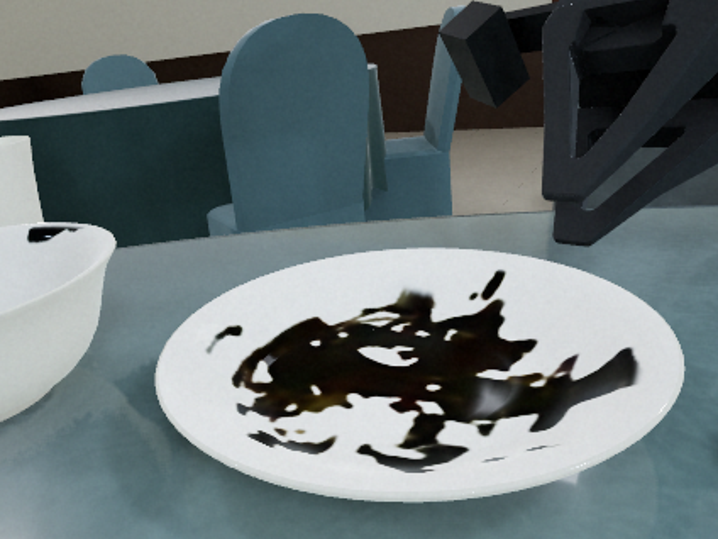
Input: From the viewpoint of this shot, is the white plate at 474,331 under 20 in away? Reply YES or NO.
Output: YES
Input: From the viewpoint of this shot, is the spot at pixel 478,70 under 8 in away? Reply YES or NO.
Output: NO
Input: From the viewpoint of this shot, is the spot at pixel 610,309 under 10 in away? Reply YES or NO.
Output: YES
Input: From the viewpoint of this shot, is the spot at pixel 29,348 under 12 in away? Reply YES or NO.
Output: YES
Input: From the viewpoint of this shot, is the spot at pixel 579,160 under 14 in away? Reply YES or NO.
Output: YES
